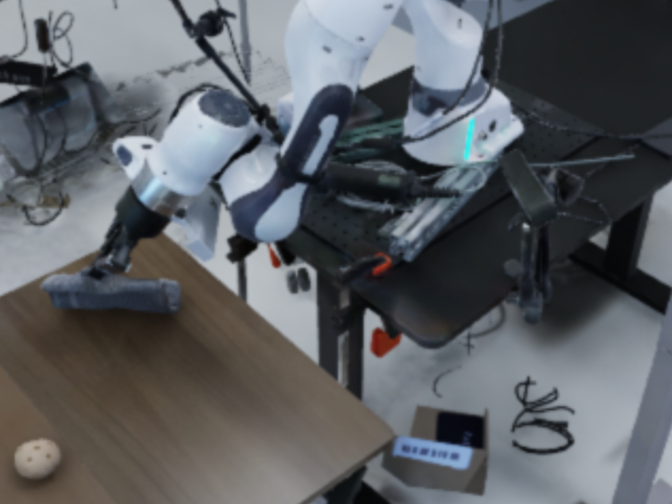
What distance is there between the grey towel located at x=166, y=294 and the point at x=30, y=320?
0.23 meters

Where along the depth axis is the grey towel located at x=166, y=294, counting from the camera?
1.56 meters

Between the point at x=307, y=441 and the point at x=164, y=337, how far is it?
0.31 meters

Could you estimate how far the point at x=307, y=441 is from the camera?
1.44 meters

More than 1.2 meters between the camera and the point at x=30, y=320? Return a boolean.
True

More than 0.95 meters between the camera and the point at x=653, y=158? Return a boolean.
True

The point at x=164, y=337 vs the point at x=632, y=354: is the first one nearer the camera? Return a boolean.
True

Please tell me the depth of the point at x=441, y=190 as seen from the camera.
1.65 meters

